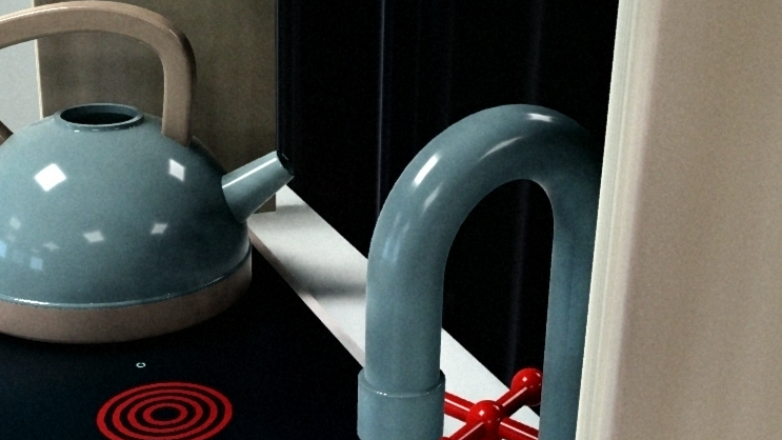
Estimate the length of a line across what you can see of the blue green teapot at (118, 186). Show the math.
True size ≈ 14.5 cm
Edge pixels: (92, 0), (140, 339)
Size in pixels = √((140 − 92)² + (339 − 0)²) = 342 px
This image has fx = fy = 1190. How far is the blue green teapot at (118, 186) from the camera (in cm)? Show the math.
Depth = focal length × true size ÷ size in pixels = 1190 × 14.5 ÷ 342 = 50.5 cm
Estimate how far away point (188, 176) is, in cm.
51.9
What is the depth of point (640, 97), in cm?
14.7
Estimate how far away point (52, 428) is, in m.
0.44
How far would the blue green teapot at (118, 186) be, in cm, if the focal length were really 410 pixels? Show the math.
Depth = focal length × true size ÷ size in pixels = 410 × 14.5 ÷ 342 = 17.4 cm
